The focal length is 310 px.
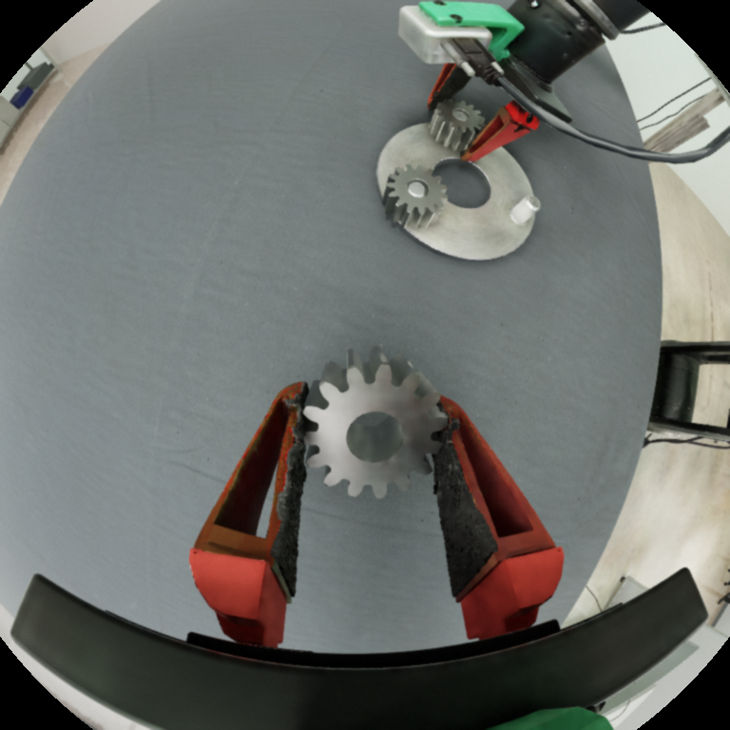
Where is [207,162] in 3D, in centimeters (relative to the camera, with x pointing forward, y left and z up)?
(20.8, 13.6, 17.6)

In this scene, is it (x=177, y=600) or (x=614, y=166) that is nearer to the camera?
(x=177, y=600)

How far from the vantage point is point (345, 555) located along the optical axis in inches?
8.26

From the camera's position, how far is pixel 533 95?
11.4cm

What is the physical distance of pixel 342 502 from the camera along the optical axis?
21.1 cm

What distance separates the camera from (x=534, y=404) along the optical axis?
0.724 feet

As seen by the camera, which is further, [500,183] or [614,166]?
[614,166]

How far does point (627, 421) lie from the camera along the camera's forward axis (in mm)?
228

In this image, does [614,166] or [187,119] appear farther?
[614,166]

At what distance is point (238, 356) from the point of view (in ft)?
0.682

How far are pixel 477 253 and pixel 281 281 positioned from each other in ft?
0.472

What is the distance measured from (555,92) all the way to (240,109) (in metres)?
0.370

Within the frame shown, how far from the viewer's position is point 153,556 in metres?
0.199

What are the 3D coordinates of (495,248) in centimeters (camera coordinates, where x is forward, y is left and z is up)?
(21.3, -9.9, 8.8)

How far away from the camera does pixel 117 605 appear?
7.58 inches

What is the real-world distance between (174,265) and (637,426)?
448mm

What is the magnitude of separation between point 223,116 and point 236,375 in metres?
0.246

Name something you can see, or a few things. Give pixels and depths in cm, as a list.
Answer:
- steel gear (364, 392): 8.1 cm
